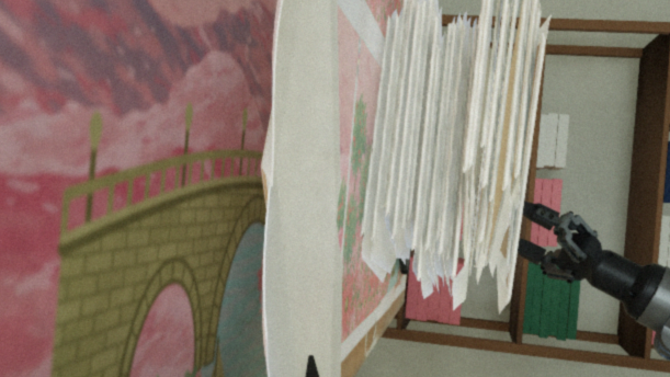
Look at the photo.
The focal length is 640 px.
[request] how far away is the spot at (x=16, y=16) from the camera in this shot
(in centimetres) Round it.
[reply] I'd say 11 cm.
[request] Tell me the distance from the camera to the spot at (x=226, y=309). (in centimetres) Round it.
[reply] 23 cm.
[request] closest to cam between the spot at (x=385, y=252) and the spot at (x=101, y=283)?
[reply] The spot at (x=101, y=283), I think.
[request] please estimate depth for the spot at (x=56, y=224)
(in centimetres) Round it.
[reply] Roughly 13 cm from the viewpoint.
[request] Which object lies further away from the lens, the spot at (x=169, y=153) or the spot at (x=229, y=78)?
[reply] That's the spot at (x=229, y=78).
